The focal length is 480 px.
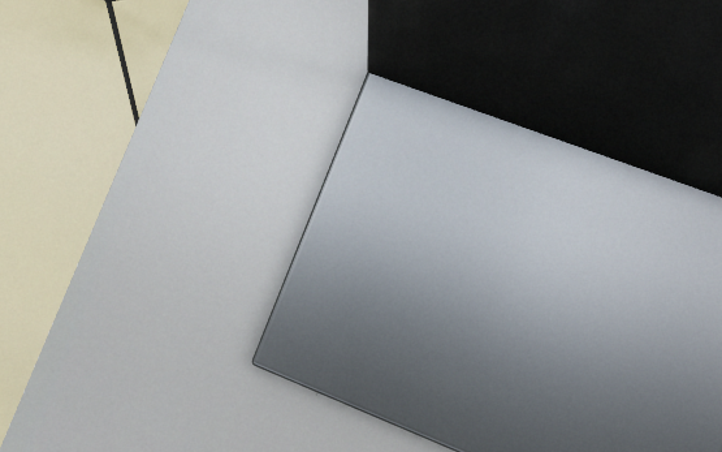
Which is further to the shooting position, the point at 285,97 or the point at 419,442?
the point at 285,97

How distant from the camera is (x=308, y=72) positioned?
40.3 cm

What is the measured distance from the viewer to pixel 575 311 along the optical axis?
34.6 cm

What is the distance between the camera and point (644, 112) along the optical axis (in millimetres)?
299

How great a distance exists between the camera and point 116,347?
39.9 centimetres

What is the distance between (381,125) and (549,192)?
13.7 centimetres

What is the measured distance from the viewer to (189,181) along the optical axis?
405mm

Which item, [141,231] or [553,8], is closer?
[553,8]

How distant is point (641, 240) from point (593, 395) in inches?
4.65

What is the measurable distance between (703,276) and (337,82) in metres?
0.315

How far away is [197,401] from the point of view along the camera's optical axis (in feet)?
1.273

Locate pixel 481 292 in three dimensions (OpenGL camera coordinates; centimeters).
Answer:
(9.0, -4.9, -35.5)

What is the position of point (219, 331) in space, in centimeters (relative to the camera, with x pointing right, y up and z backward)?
(-11.4, -8.5, -39.1)

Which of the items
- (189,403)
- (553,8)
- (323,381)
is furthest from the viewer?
(189,403)

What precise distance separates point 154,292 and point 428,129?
0.845ft

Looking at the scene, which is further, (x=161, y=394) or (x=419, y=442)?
(x=161, y=394)

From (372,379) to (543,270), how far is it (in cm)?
15.0

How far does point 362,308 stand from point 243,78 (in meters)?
0.215

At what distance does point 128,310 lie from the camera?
401mm

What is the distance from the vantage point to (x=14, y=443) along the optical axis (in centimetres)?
40.1

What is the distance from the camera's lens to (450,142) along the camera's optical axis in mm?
367

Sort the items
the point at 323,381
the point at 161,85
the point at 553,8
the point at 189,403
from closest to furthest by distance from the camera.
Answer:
1. the point at 553,8
2. the point at 323,381
3. the point at 189,403
4. the point at 161,85

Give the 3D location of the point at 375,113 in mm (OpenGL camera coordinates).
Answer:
(11, 88, -375)
